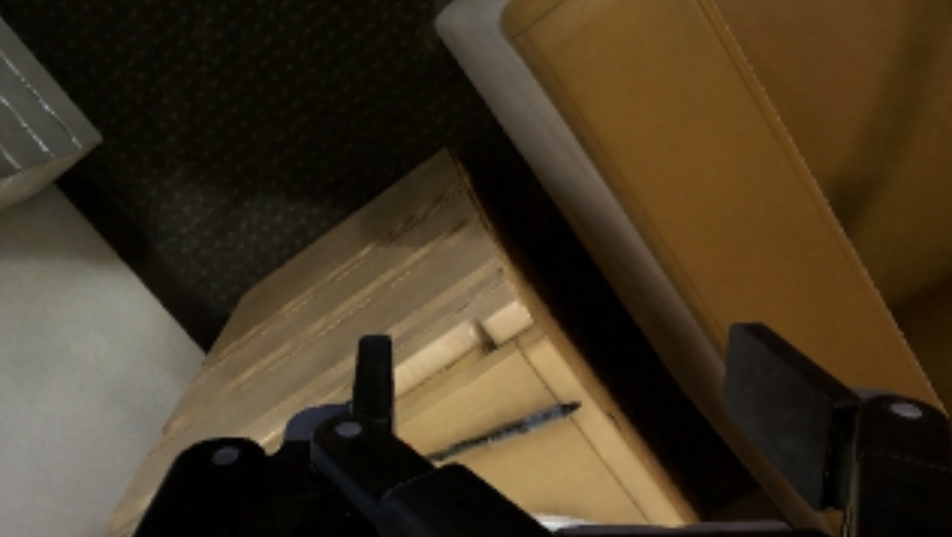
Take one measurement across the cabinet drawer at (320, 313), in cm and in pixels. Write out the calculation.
Physical span ≈ 38.1 cm
Edge pixels: (172, 413), (478, 207)
Span in the image = √((478 - 172)² + (413 - 207)²) = 369 px
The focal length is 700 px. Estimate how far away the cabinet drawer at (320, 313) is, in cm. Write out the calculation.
Distance from the camera = focal length · physical span / span in the image = 700 · 38.1 / 369 = 72.3 cm
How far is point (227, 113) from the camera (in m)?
1.086
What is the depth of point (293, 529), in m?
0.106
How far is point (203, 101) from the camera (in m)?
1.081
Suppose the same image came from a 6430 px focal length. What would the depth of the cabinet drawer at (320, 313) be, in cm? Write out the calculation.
Distance from the camera = focal length · physical span / span in the image = 6430 · 38.1 / 369 = 663.9 cm
